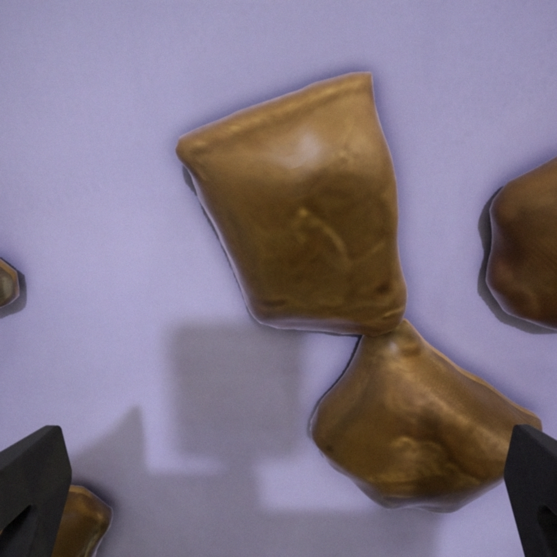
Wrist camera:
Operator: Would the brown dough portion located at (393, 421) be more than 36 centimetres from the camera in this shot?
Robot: Nope
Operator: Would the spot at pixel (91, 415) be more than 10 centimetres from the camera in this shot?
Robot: Yep
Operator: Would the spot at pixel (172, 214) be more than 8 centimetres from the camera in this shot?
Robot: Yep
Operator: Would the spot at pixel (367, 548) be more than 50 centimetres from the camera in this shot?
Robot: Nope
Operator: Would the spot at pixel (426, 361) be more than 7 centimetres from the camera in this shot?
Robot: Yep
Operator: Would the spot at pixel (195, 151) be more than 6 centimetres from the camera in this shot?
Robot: Yep
